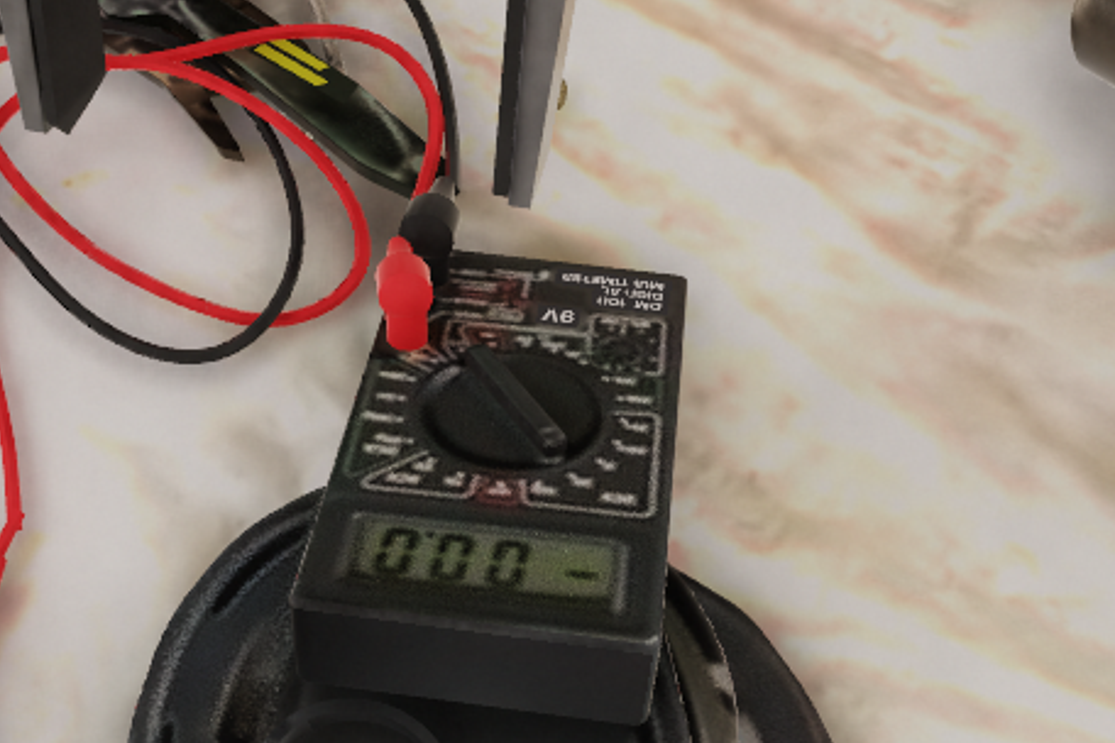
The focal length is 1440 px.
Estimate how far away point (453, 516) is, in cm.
27.7
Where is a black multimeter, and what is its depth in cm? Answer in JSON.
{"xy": [514, 377], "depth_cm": 30.2}
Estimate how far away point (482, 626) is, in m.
0.257
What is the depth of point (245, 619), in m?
0.295
